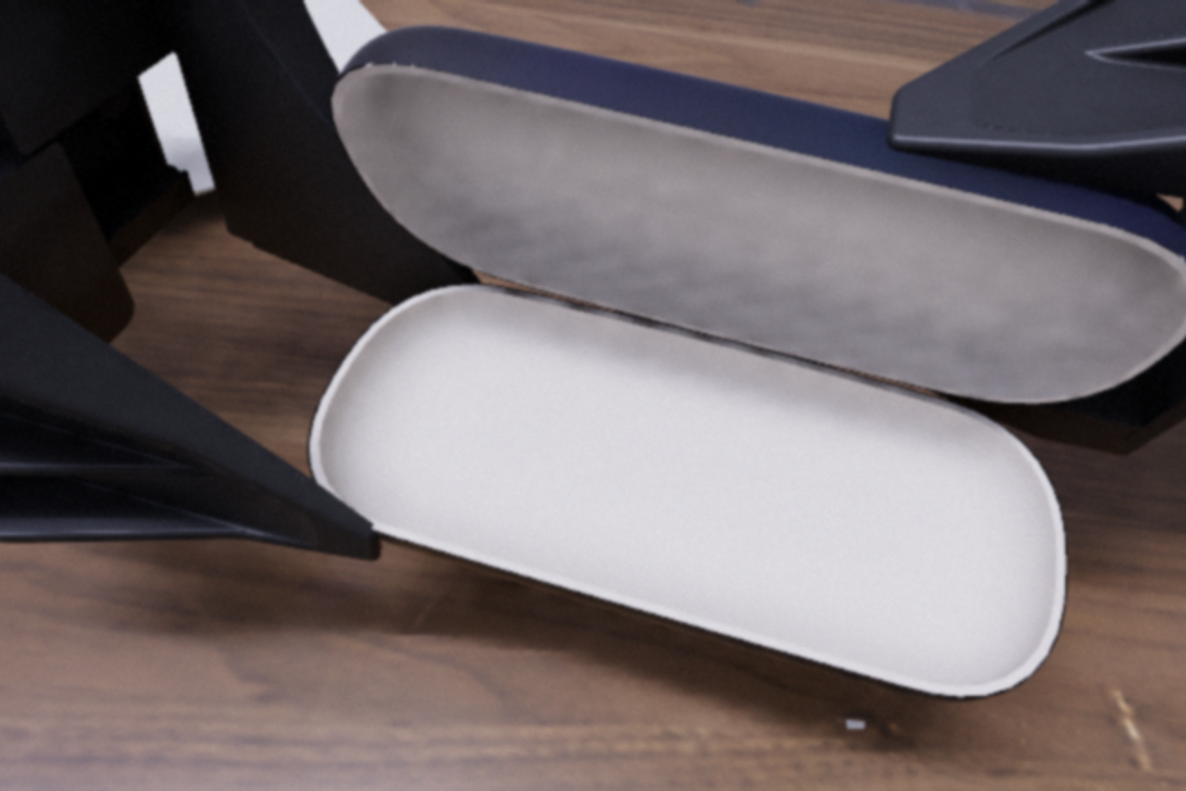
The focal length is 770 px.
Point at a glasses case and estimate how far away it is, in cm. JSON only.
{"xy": [731, 471], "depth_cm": 18.4}
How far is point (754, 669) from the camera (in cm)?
22.3
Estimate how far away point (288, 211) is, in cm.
19.0
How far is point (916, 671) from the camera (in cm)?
15.8
